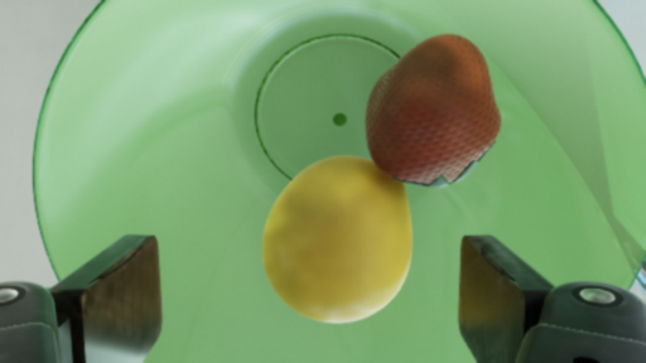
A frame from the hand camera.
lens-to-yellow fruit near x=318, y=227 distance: 17.7 centimeters
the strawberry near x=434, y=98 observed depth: 16.3 centimeters
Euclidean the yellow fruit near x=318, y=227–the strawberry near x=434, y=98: 5.4 centimeters
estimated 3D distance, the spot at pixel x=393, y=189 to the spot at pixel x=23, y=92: 14.6 centimeters
